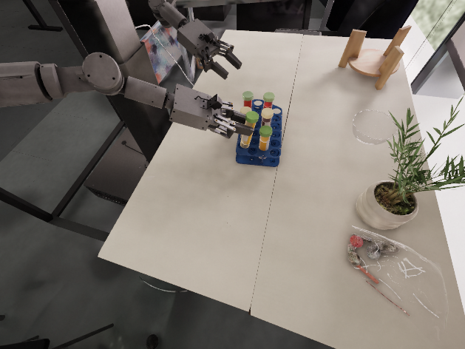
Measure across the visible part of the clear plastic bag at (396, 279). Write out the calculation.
Actual size: about 11.9 cm
Edge pixels: (381, 297), (420, 254)
Size in the image = sqrt((420 - 381)^2 + (297 - 254)^2) = 58 px
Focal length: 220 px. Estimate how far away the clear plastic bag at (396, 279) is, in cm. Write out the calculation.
Depth = focal length * actual size / size in the image = 220 * 11.9 / 58 = 45.1 cm
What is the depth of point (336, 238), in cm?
53.6
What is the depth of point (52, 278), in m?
1.297
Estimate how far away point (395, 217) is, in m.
0.476
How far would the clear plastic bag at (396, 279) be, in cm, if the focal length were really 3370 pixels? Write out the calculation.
Depth = focal length * actual size / size in the image = 3370 * 11.9 / 58 = 691.4 cm
